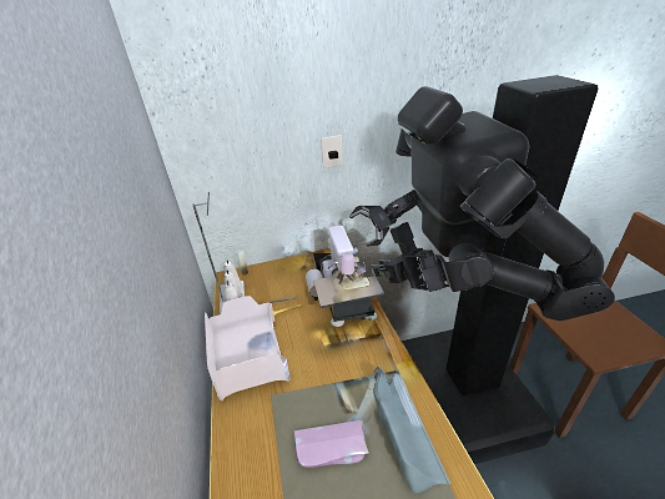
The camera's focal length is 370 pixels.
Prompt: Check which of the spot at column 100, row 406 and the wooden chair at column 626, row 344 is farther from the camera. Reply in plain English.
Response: When the spot at column 100, row 406 and the wooden chair at column 626, row 344 are compared by camera distance, the farther is the wooden chair at column 626, row 344.

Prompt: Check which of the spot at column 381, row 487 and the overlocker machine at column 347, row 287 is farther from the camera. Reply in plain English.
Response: When the spot at column 381, row 487 and the overlocker machine at column 347, row 287 are compared by camera distance, the farther is the overlocker machine at column 347, row 287.

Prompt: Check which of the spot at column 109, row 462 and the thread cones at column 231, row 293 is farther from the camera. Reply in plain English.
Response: When the spot at column 109, row 462 and the thread cones at column 231, row 293 are compared by camera distance, the farther is the thread cones at column 231, row 293.

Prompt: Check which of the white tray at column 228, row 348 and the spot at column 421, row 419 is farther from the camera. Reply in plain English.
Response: When the white tray at column 228, row 348 and the spot at column 421, row 419 are compared by camera distance, the farther is the white tray at column 228, row 348.

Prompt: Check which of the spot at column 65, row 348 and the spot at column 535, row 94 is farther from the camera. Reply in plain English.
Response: When the spot at column 65, row 348 and the spot at column 535, row 94 are compared by camera distance, the farther is the spot at column 535, row 94.

